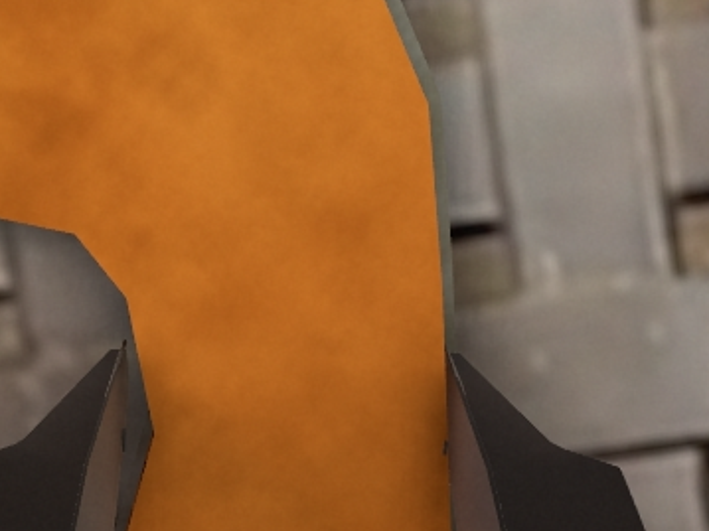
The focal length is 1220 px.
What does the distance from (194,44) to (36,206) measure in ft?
0.08

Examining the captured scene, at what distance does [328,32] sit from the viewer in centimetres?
13.9

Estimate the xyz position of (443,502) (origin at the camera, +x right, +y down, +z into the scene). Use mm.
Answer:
(10, 27, 141)

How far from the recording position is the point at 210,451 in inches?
5.46

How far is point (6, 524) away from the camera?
103 mm

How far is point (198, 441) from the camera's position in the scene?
0.14m

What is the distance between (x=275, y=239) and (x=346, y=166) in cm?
1.2

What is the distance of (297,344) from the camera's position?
0.14 m

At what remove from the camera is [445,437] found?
0.462 feet

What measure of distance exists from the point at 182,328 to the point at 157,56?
3.1 centimetres

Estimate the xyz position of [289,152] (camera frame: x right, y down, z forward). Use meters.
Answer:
(-0.007, -0.013, 0.139)

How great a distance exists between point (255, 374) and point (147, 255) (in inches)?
0.72

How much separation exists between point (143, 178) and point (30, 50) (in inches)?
0.76

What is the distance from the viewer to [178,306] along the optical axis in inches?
5.44

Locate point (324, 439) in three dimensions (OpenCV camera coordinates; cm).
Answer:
(-0.3, 2.0, 14.0)

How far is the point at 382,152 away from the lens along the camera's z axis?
140mm

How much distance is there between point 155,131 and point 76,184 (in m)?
0.01

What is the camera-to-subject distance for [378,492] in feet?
0.46
